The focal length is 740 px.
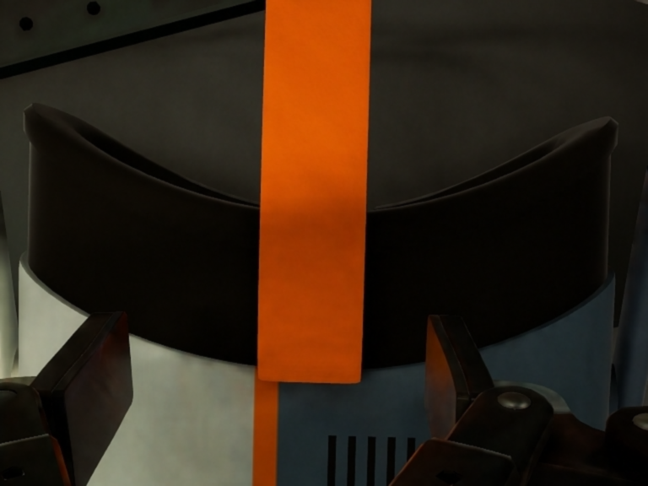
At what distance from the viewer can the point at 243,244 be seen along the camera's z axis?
187mm

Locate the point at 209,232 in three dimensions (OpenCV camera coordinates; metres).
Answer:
(-0.029, -0.003, 0.186)

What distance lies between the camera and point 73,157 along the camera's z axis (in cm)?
19.1

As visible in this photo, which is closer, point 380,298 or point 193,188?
point 380,298

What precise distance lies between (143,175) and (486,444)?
0.407 ft

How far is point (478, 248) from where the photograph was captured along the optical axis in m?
0.188

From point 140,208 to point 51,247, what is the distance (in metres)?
0.030

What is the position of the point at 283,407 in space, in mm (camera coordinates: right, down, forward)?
(-10, 42, 187)

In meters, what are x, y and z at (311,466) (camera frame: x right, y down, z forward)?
(-0.003, 0.057, 0.188)

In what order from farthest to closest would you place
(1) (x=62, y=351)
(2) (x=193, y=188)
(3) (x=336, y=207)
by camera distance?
(2) (x=193, y=188) > (3) (x=336, y=207) > (1) (x=62, y=351)

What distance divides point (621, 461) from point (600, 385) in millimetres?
103

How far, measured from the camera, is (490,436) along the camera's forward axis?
102 mm

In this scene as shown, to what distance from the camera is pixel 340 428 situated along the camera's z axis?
0.187 metres

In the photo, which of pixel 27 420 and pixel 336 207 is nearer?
pixel 27 420

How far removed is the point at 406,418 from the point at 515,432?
86 millimetres

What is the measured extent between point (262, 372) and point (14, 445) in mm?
90

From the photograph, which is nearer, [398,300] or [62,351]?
[62,351]

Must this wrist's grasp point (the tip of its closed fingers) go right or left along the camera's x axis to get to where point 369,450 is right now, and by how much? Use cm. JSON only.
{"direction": "right", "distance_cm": 2.1}

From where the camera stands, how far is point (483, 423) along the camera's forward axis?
10.5cm

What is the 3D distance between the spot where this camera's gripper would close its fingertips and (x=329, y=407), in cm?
3.1

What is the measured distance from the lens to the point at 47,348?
7.73 inches

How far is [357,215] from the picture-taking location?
0.174 metres

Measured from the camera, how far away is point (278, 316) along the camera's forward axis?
175 mm

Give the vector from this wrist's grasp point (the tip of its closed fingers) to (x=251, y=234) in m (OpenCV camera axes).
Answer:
(-0.008, -0.025, 0.022)

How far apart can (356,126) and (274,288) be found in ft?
0.140

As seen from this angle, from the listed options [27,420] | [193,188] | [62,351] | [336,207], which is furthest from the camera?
[193,188]

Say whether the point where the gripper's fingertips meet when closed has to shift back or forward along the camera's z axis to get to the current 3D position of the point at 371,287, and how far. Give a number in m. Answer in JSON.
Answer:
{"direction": "forward", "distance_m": 0.023}
